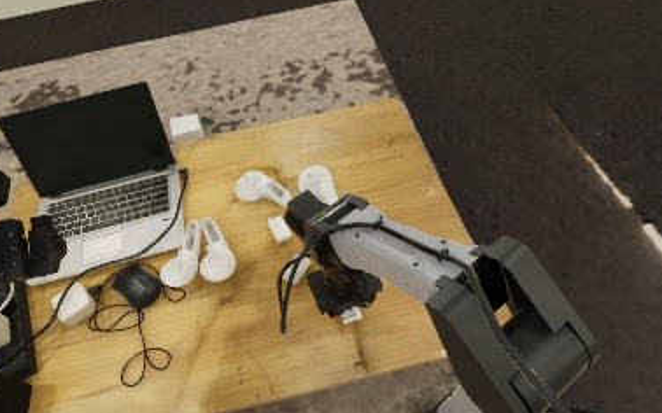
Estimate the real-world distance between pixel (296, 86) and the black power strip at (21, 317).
0.981 m
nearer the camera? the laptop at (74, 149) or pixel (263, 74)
The laptop at (74, 149)
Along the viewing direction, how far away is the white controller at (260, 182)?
0.927 m
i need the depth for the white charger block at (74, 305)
0.803 m
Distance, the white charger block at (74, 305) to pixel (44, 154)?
0.335 m
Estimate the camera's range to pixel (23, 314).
0.807 m
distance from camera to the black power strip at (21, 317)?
0.797 m
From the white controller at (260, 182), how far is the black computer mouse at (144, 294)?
0.310 m
